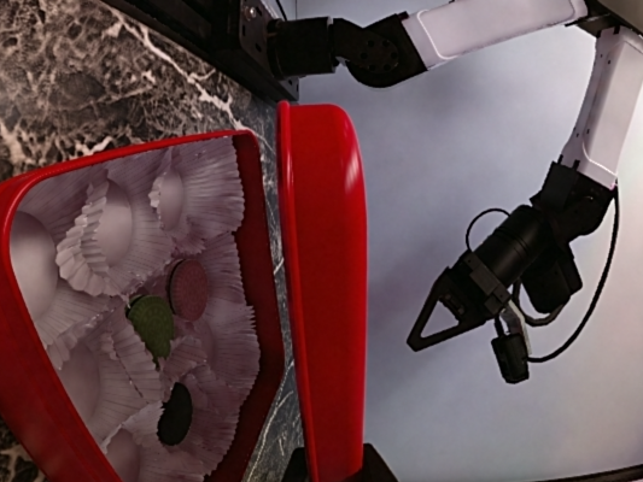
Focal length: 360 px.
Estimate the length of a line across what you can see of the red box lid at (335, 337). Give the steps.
True span ≈ 1.4 cm
Endpoints: (292, 341), (366, 335)
Apparent span = √((366 - 292)² + (341 - 335)²) = 74 px
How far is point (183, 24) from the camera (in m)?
0.199
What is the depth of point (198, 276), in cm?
22.8
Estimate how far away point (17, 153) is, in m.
0.100
